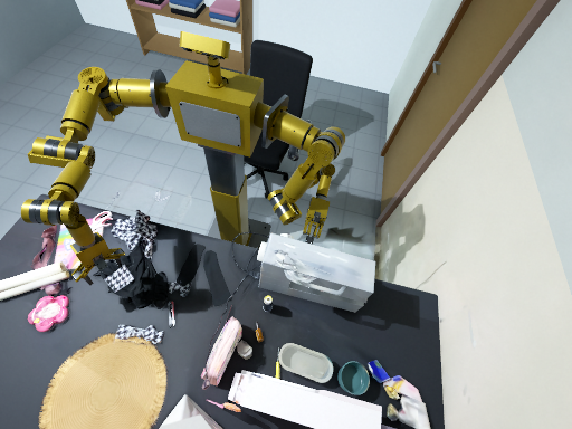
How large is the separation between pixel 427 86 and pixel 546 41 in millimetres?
1132

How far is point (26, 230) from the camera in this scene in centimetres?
122.4

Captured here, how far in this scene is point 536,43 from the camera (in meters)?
1.04

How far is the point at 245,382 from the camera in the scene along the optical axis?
888 mm

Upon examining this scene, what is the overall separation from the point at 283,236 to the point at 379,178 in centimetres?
188.6

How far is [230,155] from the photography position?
1.22m

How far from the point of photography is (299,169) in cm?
106.1

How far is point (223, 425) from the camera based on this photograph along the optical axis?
941 millimetres

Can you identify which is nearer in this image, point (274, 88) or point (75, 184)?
point (75, 184)

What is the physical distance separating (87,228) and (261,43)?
1.63 meters

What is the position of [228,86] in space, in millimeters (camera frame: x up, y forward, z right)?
(460, 1015, -207)

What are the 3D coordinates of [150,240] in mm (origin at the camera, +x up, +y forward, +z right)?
(-114, 1227, -590)

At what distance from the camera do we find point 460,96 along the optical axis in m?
1.50

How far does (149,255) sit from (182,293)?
0.23 meters

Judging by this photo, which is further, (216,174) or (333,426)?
(216,174)

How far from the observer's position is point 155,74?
3.391ft

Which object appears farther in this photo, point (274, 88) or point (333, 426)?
point (274, 88)

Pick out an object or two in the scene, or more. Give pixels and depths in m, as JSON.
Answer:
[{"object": "long white box", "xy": [330, 404], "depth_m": 0.791}, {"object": "pink floral pouch", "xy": [230, 336], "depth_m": 0.954}, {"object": "crumpled black garment", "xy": [144, 282], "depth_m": 1.152}, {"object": "pink flower-shaped dish", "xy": [44, 321], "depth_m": 1.036}, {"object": "grey sewing machine", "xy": [352, 291], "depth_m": 0.977}, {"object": "round straw placemat", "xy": [80, 390], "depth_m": 0.949}]
